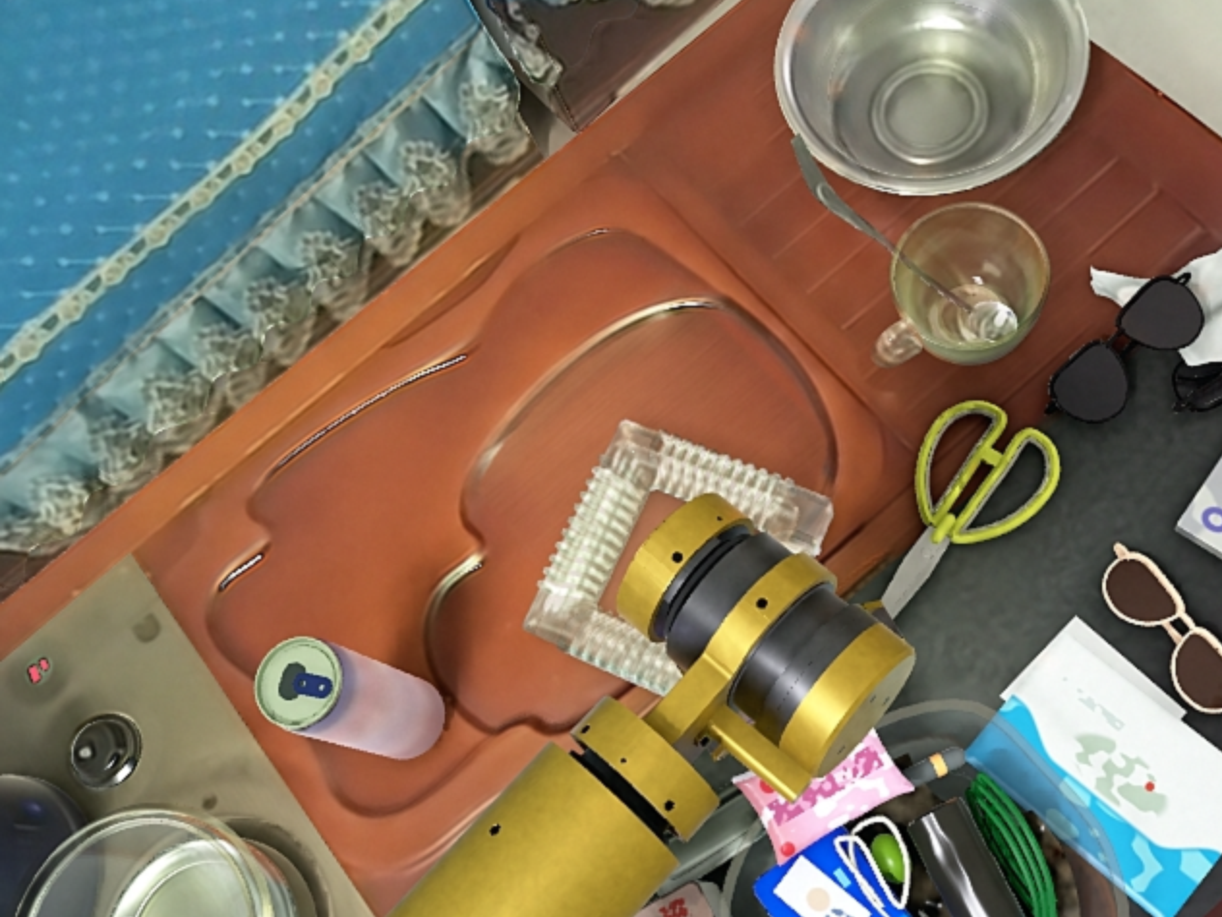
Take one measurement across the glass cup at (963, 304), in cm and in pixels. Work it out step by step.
Real span ~ 11.3 cm
Edges: (951, 361), (985, 203)
Apparent span = sqrt((985 - 951)**2 + (361 - 203)**2) = 162 px
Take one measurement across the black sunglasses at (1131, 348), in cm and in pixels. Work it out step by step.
Real span ~ 11.9 cm
Edges: (1066, 413), (1190, 291)
Apparent span = sqrt((1190 - 1066)**2 + (413 - 291)**2) = 174 px
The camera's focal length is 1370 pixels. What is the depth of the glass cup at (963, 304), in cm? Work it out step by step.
Distance = focal length * real span / apparent span = 1370 * 11.3 / 162 = 95.6 cm
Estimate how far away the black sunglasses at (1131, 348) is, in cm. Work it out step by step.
Distance = focal length * real span / apparent span = 1370 * 11.9 / 174 = 93.7 cm
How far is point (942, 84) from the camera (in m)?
1.072
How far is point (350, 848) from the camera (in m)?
0.963
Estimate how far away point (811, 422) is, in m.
1.011
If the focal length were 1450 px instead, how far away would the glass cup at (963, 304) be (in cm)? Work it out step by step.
Distance = focal length * real span / apparent span = 1450 * 11.3 / 162 = 101.1 cm
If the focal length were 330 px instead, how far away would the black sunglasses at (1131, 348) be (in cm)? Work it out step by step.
Distance = focal length * real span / apparent span = 330 * 11.9 / 174 = 22.6 cm
